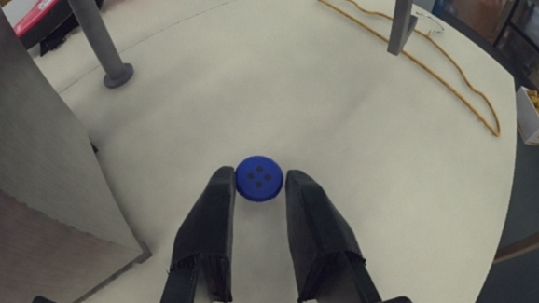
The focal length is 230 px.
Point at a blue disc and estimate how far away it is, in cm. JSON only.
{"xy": [255, 171], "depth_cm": 10.1}
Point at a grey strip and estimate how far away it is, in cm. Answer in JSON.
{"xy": [401, 23], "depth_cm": 6.4}
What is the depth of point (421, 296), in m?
0.09
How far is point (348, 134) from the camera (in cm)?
15.3
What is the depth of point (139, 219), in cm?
12.8
